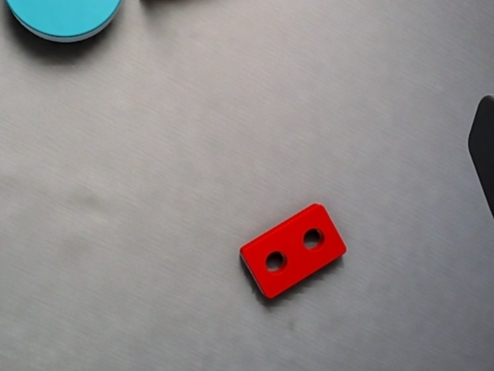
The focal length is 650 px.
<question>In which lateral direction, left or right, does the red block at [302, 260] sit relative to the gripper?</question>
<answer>right</answer>
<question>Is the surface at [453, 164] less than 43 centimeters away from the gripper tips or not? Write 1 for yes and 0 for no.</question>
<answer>1</answer>
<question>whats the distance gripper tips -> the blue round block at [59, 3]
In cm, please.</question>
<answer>17.9 centimeters</answer>
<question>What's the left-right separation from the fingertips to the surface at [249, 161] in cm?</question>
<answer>right: 2.9 centimeters</answer>
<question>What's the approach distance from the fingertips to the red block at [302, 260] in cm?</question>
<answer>12.3 centimeters</answer>
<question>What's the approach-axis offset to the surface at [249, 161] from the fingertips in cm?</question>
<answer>15.1 centimeters</answer>
